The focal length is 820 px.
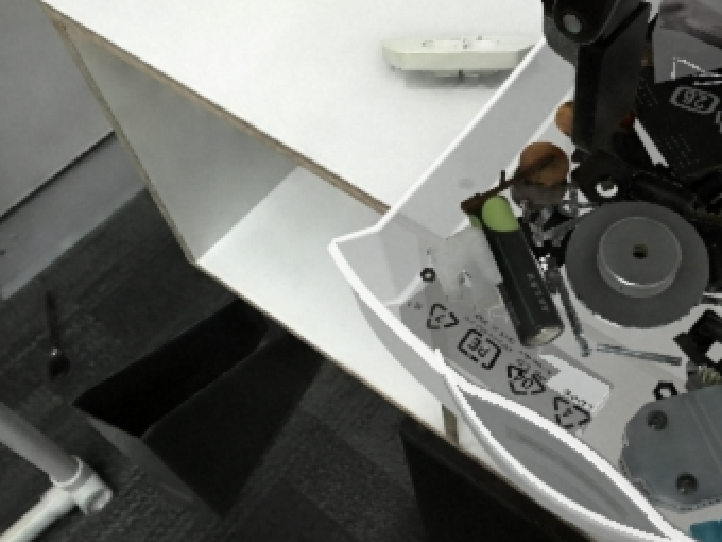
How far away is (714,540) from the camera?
0.201 metres

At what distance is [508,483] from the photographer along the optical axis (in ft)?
2.120

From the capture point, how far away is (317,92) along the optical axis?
18.30 inches

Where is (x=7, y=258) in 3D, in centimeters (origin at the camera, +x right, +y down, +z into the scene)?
(-56.4, -2.5, 143.8)

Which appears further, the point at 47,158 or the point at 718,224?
the point at 47,158

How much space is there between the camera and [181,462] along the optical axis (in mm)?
1014

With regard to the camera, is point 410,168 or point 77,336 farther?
point 77,336

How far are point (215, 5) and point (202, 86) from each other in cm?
6.8

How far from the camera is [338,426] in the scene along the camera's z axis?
3.948ft

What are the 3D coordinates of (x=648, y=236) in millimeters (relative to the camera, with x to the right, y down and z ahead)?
(88, -10, 240)

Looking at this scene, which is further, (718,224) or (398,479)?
(398,479)

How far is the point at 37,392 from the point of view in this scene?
1303 mm

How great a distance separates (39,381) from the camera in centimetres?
131.2

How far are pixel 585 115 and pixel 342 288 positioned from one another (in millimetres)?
560

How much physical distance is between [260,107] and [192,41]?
0.072 meters

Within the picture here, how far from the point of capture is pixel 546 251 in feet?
0.852

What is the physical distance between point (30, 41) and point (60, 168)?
25.6 centimetres
